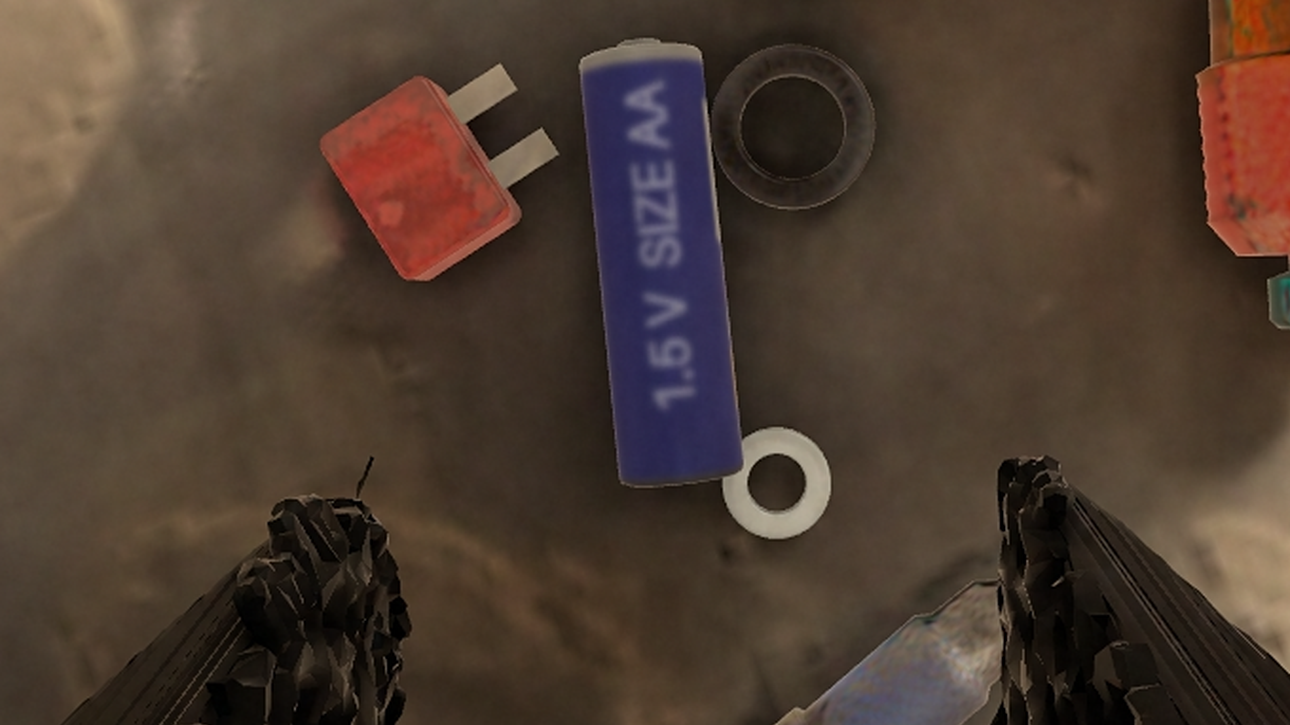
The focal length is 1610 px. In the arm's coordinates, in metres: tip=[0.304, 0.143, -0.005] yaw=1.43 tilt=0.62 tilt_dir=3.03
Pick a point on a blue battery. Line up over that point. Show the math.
Blue battery: pixel (623, 116)
Where the gripper would land: (722, 441)
Error right in the image ≈ -0.010 m
Error up in the image ≈ 0.038 m
Image right, in the arm's axes = (cos(yaw), sin(yaw)) = (cos(1.43), sin(1.43)) = (0.140, 0.990)
Image up, in the arm's axes = (-sin(yaw), cos(yaw)) = (-0.990, 0.140)
Move = error right × image right + error up × image up = -0.010 × (0.140, 0.990) + 0.038 × (-0.990, 0.140) = (-0.039, -0.005) m
Target = tip + move = (0.304, 0.143) + (-0.039, -0.005) = (0.265, 0.138) m
Length of the move = √((-0.039)² + (-0.005)²) = 0.039 m
Already lined up (within 0.02 m)? 0.039 ≥ 0.02, so no
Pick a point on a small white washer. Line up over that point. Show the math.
Small white washer: pixel (765, 519)
Where the gripper would land: (722, 441)
Error right in the image ≈ 0.005 m
Error up in the image ≈ -0.010 m
Image right, in the arm's axes = (cos(yaw), sin(yaw)) = (cos(1.43), sin(1.43)) = (0.140, 0.990)
Image up, in the arm's axes = (-sin(yaw), cos(yaw)) = (-0.990, 0.140)
Move = error right × image right + error up × image up = 0.005 × (0.140, 0.990) + (-0.010) × (-0.990, 0.140) = (0.011, 0.004) m
Target = tip + move = (0.304, 0.143) + (0.011, 0.004) = (0.315, 0.147) m
Length of the move = √(0.011² + 0.004²) = 0.012 m
Already lined up (within 0.02 m)? 0.012 < 0.02, so yes
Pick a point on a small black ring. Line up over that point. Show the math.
Small black ring: pixel (795, 192)
Where the gripper would land: (722, 441)
Error right in the image ≈ 0.009 m
Error up in the image ≈ 0.029 m
Image right, in the arm's axes = (cos(yaw), sin(yaw)) = (cos(1.43), sin(1.43)) = (0.140, 0.990)
Image up, in the arm's axes = (-sin(yaw), cos(yaw)) = (-0.990, 0.140)
Move = error right × image right + error up × image up = 0.009 × (0.140, 0.990) + 0.029 × (-0.990, 0.140) = (-0.027, 0.013) m
Target = tip + move = (0.304, 0.143) + (-0.027, 0.013) = (0.277, 0.156) m
Length of the move = √((-0.027)² + 0.013²) = 0.030 m
Already lined up (within 0.02 m)? 0.030 ≥ 0.02, so no
